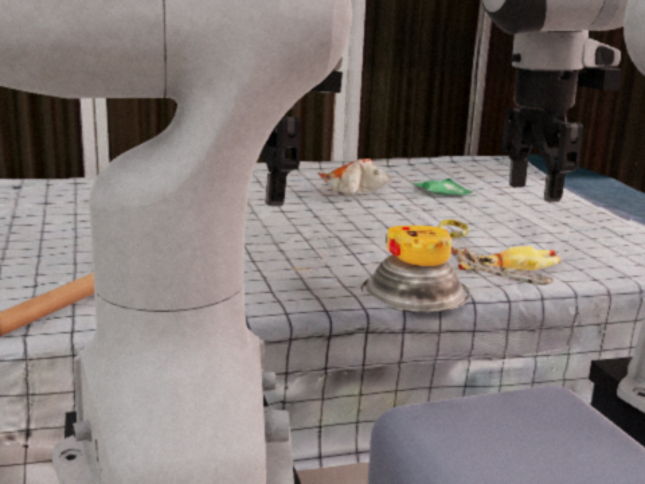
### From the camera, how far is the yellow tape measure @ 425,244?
Approximately 955 mm

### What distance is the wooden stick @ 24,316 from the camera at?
Approximately 857 mm

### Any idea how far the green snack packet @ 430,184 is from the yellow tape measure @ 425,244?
Approximately 530 mm

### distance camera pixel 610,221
Approximately 1318 mm

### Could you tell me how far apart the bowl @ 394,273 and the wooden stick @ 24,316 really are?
Approximately 425 mm

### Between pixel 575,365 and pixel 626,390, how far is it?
Approximately 318 mm

